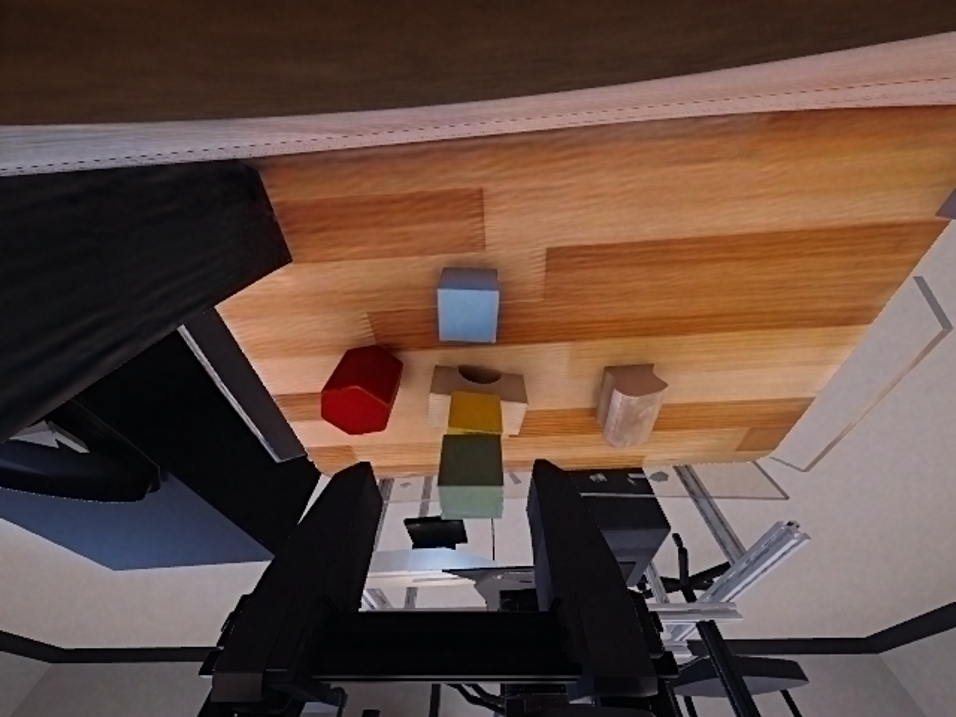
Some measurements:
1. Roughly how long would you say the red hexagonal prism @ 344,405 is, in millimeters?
55 mm
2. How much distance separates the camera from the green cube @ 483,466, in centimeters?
14.1 cm
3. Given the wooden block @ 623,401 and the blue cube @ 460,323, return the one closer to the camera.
the blue cube
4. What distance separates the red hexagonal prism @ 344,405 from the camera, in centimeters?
16.9 cm
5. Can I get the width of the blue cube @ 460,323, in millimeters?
29 mm
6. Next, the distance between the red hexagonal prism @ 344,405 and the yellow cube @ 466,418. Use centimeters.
6.9 cm
